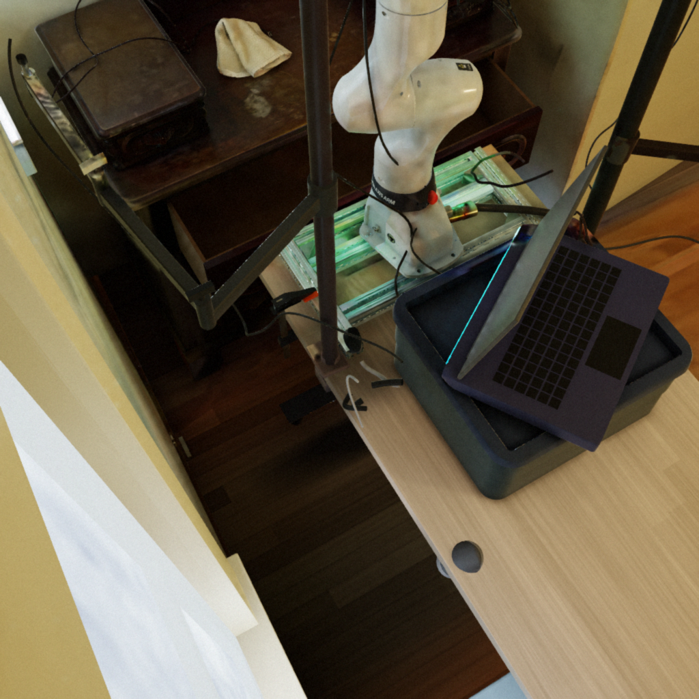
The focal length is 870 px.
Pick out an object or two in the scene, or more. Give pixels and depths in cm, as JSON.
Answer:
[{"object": "laptop", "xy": [545, 305], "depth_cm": 144.5}, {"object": "white cloth", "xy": [244, 40], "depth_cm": 199.1}]

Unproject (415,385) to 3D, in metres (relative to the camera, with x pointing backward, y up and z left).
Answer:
(-1.586, -0.066, -0.121)

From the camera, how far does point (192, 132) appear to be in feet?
6.204

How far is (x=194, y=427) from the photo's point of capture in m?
2.498

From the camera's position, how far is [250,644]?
1593 millimetres

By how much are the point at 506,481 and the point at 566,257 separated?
400 millimetres

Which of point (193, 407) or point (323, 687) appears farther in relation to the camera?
point (193, 407)

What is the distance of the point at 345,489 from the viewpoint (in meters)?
2.408

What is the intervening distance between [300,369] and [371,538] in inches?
21.76

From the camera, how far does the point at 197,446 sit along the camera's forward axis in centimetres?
247.0

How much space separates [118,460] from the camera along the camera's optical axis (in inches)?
31.80

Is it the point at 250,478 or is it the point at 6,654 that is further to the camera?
the point at 250,478

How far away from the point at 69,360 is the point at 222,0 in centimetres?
170.5

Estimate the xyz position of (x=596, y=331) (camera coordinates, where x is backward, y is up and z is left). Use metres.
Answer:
(-1.421, 0.030, -0.405)

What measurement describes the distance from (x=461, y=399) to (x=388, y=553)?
3.400 ft

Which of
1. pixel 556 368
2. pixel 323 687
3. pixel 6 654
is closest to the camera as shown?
pixel 6 654

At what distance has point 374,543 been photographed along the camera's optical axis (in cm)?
233.5

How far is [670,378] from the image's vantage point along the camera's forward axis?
1424mm
